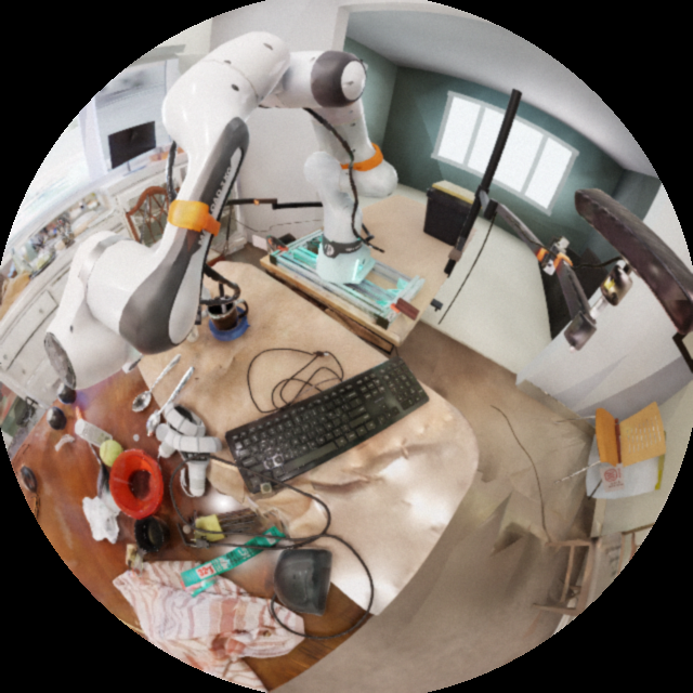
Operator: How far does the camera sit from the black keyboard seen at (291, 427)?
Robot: Approx. 0.466 meters.
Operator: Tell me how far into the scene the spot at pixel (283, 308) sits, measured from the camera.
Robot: Approx. 0.672 meters.
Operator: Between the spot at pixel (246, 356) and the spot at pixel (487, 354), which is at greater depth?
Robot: The spot at pixel (487, 354).
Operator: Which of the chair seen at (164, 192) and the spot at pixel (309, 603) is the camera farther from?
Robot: The chair seen at (164, 192).
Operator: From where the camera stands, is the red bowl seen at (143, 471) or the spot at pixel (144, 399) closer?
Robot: The red bowl seen at (143, 471).
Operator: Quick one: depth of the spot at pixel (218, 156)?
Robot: Approx. 0.152 meters.
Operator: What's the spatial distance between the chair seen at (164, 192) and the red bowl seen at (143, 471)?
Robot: Approx. 1.672 meters.
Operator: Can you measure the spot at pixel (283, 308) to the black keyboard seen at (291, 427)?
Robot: Approx. 0.348 meters.
